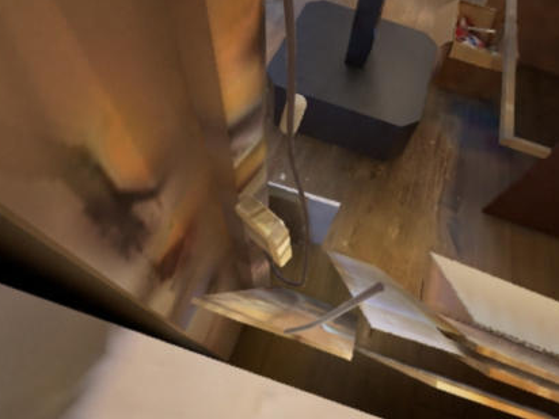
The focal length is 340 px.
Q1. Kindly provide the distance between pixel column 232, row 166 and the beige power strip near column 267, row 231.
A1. 88 mm.

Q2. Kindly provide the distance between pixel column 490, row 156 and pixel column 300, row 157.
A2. 862 mm.

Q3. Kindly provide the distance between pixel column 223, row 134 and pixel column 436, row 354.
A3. 1044 mm.

